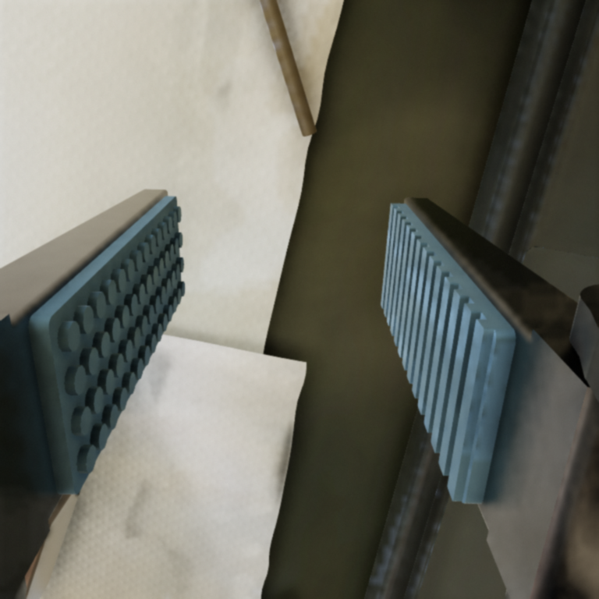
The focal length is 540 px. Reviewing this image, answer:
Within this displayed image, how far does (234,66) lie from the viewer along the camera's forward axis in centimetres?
16.6

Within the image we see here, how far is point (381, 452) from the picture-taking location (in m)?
0.21

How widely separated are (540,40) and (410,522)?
15.6 cm

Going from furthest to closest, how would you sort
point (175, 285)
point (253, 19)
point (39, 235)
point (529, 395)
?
1. point (39, 235)
2. point (253, 19)
3. point (175, 285)
4. point (529, 395)

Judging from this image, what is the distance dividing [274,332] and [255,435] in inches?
1.50

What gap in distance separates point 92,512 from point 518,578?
20.0cm

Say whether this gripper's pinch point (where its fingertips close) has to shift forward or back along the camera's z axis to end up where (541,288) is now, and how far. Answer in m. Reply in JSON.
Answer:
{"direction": "back", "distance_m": 0.049}

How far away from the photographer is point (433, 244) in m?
0.08

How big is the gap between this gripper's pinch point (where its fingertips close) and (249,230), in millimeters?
71

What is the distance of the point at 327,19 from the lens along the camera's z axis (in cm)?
16.0

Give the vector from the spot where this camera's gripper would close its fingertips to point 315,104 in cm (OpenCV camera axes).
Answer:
(0.8, -5.1, 5.6)

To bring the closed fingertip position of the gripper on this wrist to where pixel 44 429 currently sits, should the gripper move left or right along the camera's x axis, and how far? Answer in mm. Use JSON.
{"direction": "left", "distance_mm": 24}

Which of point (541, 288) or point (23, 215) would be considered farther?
point (23, 215)

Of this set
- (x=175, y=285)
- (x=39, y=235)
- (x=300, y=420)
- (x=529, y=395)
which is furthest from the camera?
(x=300, y=420)

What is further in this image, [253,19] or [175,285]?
[253,19]

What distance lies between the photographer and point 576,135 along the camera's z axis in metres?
0.14

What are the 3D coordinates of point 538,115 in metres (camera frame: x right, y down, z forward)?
(0.066, -0.051, 0.149)

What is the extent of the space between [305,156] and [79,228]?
0.10 meters

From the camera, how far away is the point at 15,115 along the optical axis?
0.17 meters

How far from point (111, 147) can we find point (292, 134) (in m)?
0.06

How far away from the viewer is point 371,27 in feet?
0.54

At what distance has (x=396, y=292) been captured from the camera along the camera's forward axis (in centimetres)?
9.8

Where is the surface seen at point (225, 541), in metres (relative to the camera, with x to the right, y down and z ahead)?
(-0.029, 0.096, 0.213)

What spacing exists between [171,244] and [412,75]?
10.9 centimetres

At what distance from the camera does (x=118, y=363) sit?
7.0 centimetres

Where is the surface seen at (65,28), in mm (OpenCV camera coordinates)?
(-71, -83, 164)

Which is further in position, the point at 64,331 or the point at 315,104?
the point at 315,104
